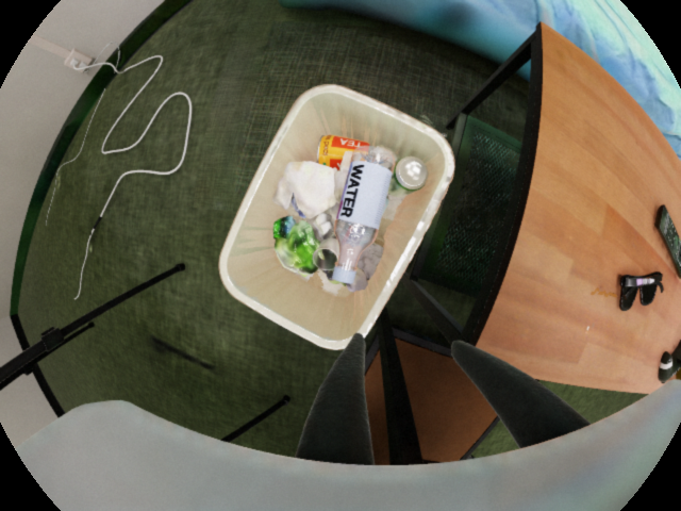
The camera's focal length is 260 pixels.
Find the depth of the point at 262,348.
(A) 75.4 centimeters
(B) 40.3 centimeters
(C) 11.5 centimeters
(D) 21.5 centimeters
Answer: A
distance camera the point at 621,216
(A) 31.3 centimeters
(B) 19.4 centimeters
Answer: B
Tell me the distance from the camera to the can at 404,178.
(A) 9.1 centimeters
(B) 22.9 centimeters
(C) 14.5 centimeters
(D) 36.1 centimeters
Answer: D
